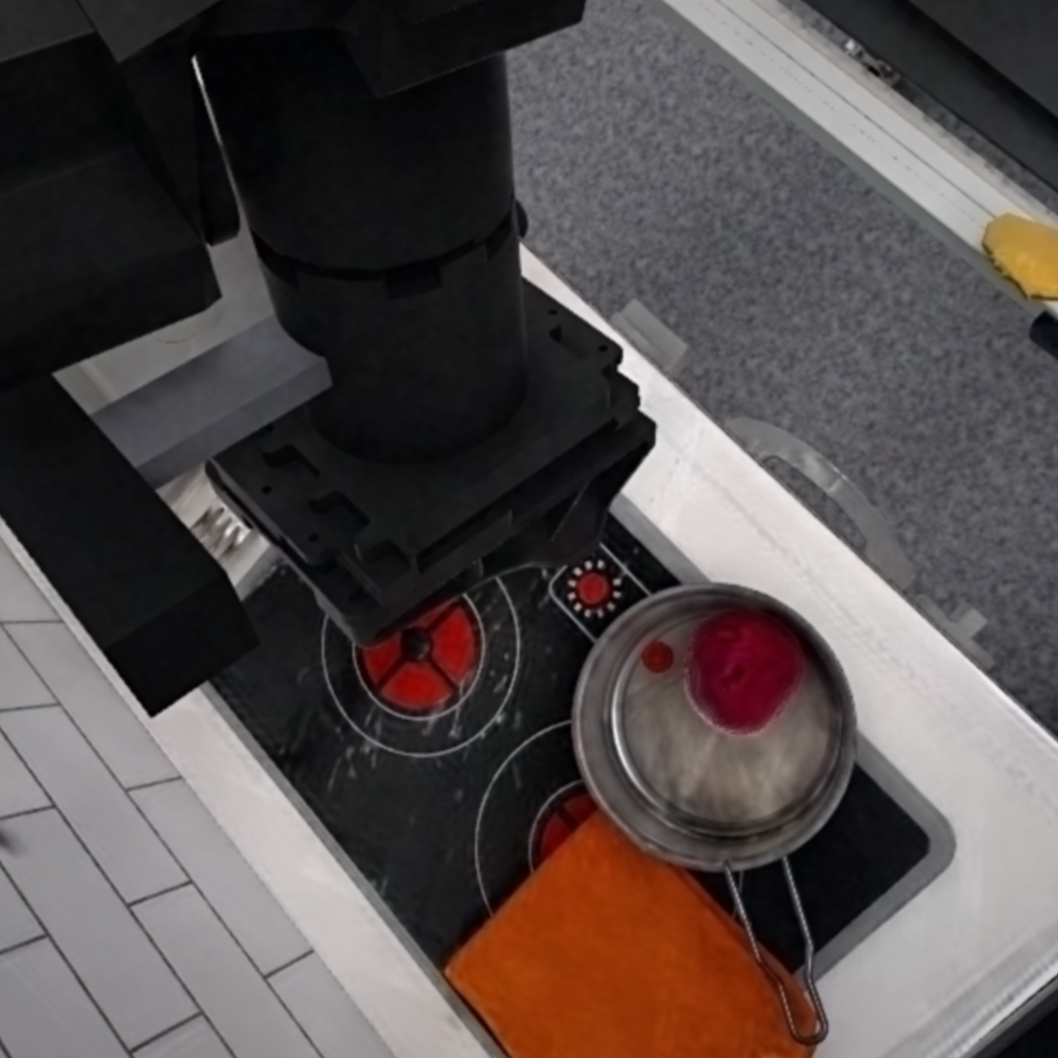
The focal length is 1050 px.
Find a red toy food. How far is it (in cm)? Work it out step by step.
Location: (742, 660)
Edge pixels: (705, 721), (774, 617)
Size in the image = √((774 - 705)² + (721 - 617)²) = 125 px
Physical size ≈ 4.5 cm
Depth = focal length · physical size / size in the image = 1050 · 4.5 / 125 = 37.8 cm
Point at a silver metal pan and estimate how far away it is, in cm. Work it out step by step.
Location: (710, 796)
Edge pixels: (676, 866), (856, 713)
Size in the image = √((856 - 676)² + (866 - 713)²) = 236 px
Physical size ≈ 8.2 cm
Depth = focal length · physical size / size in the image = 1050 · 8.2 / 236 = 36.5 cm
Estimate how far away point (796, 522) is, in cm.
38.8
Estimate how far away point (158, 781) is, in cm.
46.3
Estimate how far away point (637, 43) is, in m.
1.09
